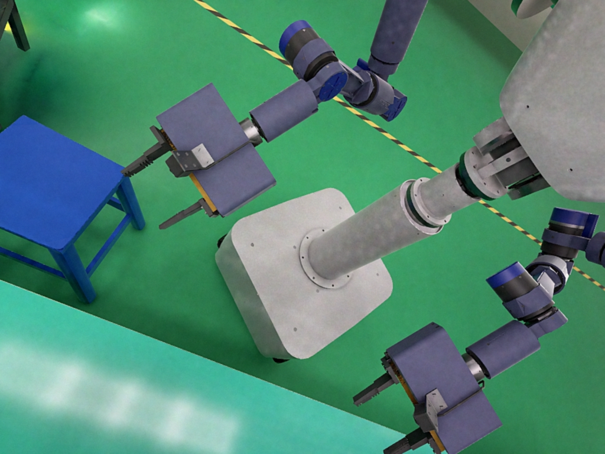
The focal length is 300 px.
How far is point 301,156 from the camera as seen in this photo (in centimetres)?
178.8

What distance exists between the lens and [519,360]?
41.7cm

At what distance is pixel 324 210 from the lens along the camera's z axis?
1300 mm

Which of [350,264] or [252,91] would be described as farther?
[252,91]

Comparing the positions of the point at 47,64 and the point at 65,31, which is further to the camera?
the point at 65,31

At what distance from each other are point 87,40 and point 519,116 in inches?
71.18

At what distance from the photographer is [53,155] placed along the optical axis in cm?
78.2

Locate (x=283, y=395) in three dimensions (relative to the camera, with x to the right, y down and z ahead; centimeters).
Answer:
(-3.1, 27.7, 50.0)

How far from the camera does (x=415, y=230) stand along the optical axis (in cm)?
77.6

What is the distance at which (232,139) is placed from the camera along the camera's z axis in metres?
0.382

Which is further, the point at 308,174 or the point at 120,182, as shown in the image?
the point at 308,174

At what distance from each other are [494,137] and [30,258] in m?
1.412

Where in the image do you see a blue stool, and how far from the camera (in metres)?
(44,179), 0.753 metres

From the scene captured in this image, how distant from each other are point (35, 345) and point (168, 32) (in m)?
1.826

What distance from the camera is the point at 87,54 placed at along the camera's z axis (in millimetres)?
1410

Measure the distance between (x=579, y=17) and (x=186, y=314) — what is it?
130.0 centimetres

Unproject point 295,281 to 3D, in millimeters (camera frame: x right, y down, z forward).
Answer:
(-25, 201, 1113)

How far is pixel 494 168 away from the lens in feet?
1.983
